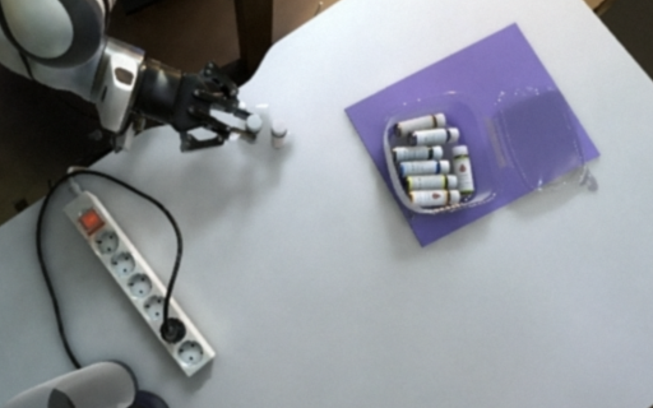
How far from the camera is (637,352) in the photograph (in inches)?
32.36

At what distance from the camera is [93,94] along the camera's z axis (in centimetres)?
59.1

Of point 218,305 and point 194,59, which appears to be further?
point 194,59

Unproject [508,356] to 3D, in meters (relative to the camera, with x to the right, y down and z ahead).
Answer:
(0.268, 0.235, 0.795)

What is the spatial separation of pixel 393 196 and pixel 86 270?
507 mm

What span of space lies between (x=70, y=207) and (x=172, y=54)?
3.340ft

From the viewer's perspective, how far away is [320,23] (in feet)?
2.800

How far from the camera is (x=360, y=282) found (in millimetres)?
785

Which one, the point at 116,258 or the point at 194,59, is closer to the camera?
the point at 116,258

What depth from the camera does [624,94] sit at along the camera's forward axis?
0.896 m

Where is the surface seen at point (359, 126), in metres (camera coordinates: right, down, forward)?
(0.045, -0.124, 0.826)

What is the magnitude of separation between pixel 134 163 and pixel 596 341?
2.537 ft

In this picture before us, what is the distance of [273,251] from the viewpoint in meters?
0.775

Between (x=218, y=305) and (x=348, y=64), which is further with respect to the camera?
(x=348, y=64)

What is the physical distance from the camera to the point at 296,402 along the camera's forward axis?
73.9 centimetres

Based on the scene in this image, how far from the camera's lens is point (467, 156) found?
815 millimetres

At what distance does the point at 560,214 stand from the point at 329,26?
48.3 centimetres
